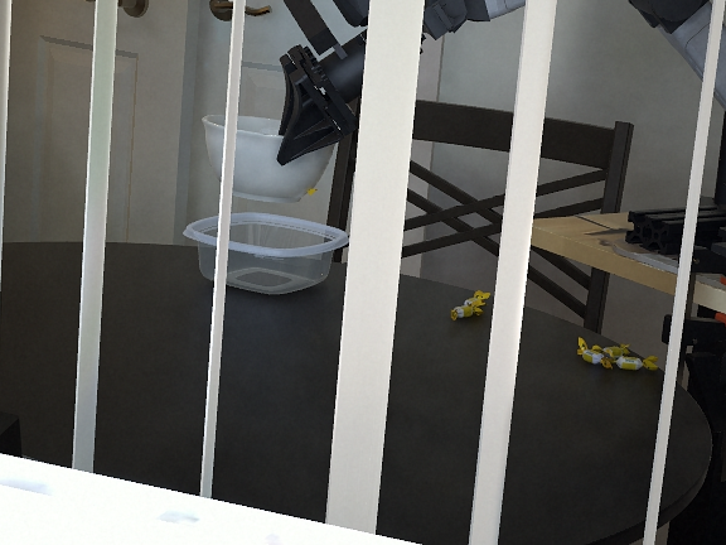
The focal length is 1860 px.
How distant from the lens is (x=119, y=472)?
1544 millimetres

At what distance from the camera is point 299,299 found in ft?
7.021

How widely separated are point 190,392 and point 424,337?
351mm

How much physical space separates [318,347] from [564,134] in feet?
3.014

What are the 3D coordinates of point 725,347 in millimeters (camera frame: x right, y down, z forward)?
(498, 103, 2564)

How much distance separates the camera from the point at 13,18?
372.9cm

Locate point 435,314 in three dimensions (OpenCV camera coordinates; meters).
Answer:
(0.083, 0.048, 2.126)

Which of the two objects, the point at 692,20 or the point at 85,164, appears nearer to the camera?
the point at 692,20

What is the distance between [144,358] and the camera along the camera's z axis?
1.862 meters

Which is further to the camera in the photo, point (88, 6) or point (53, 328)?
point (88, 6)

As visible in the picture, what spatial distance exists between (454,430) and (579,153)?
1099mm

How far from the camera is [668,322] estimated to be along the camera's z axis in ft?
6.914

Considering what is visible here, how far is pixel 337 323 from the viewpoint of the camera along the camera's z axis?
205.3cm

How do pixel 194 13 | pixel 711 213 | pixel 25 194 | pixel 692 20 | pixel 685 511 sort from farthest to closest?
pixel 25 194, pixel 194 13, pixel 685 511, pixel 711 213, pixel 692 20

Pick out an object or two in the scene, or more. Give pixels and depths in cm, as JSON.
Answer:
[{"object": "chair", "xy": [594, 150], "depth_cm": 273.6}, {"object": "clear container", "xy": [270, 242], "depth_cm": 227.5}]

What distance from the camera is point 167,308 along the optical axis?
205.4cm

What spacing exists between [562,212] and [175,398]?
3.720 feet

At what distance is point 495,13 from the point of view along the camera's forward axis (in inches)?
80.64
